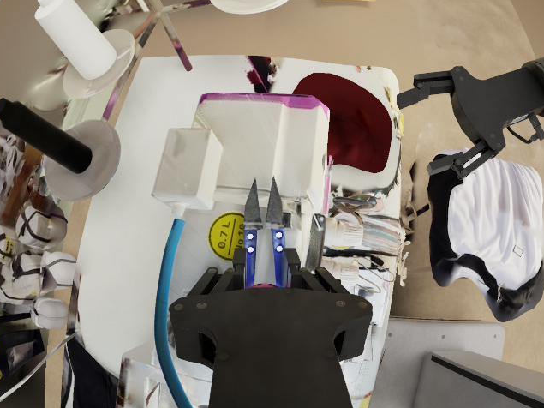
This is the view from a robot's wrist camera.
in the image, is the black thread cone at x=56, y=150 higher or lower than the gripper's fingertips higher
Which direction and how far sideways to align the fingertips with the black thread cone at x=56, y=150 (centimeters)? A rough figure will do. left 23
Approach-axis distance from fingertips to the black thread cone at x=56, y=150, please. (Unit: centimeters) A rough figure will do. 13
